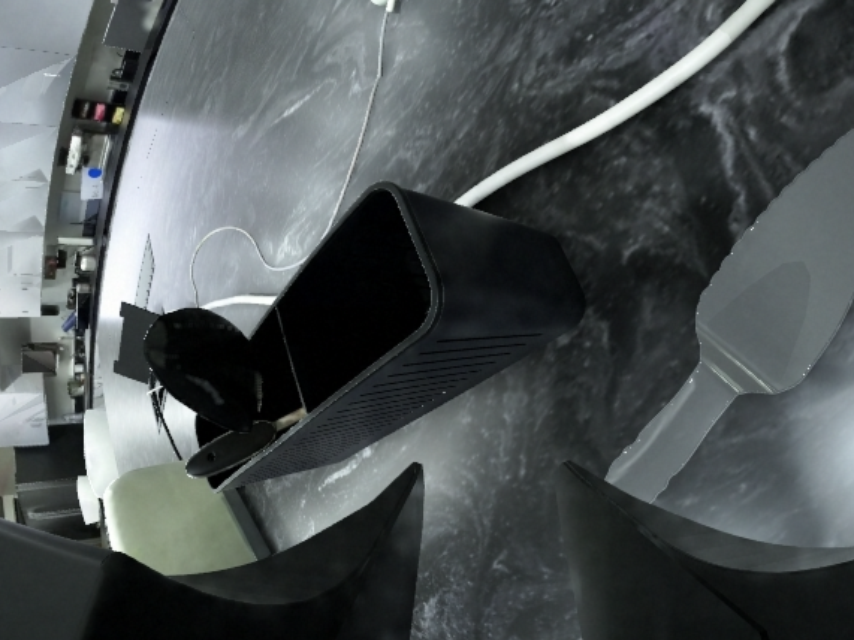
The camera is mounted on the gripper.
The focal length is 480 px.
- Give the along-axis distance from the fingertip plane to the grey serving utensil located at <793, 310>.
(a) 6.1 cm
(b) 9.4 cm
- (a) 6.1 cm
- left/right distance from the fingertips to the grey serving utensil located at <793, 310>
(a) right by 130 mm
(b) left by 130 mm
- (a) right by 130 mm
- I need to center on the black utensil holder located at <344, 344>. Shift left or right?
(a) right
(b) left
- (b) left
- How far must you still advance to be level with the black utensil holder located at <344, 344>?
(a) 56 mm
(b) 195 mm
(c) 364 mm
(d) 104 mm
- (d) 104 mm
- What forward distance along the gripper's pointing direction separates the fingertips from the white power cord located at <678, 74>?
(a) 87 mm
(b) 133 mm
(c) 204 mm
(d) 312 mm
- (b) 133 mm
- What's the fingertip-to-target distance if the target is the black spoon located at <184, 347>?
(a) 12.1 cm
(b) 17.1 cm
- (a) 12.1 cm
